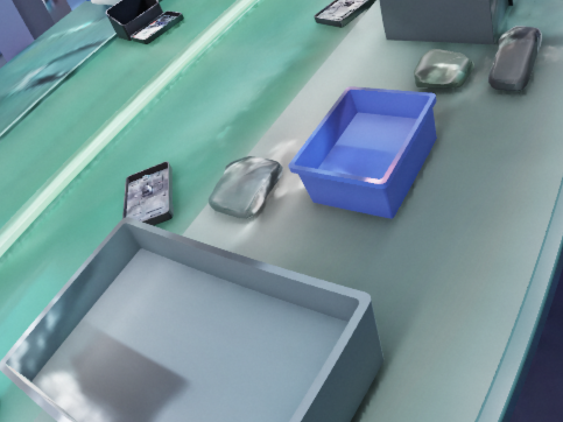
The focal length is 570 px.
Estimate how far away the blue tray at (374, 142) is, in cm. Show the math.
True size ≈ 16.9 cm
Opposite edges: (333, 206), (396, 89)
Apparent size = √((396 − 333)² + (206 − 89)²) = 133 px
Depth = focal length × true size ÷ apparent size = 570 × 16.9 ÷ 133 = 72.4 cm
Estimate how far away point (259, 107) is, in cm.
94.0
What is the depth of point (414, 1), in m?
0.880
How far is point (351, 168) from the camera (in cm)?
68.9
